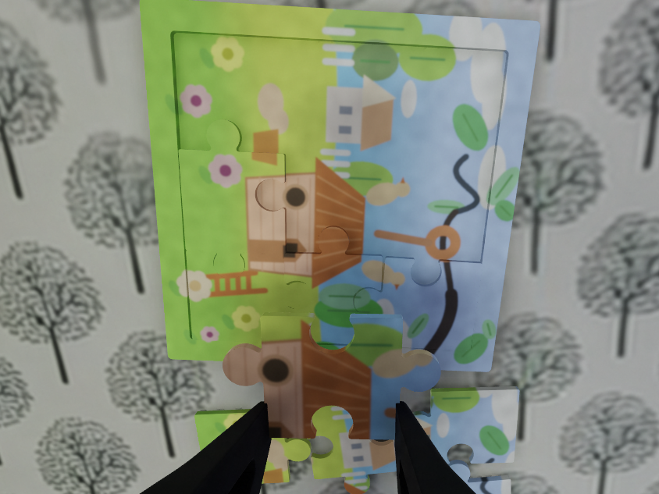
The puzzle board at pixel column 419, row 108 sits 114 mm from the gripper's fingertips.
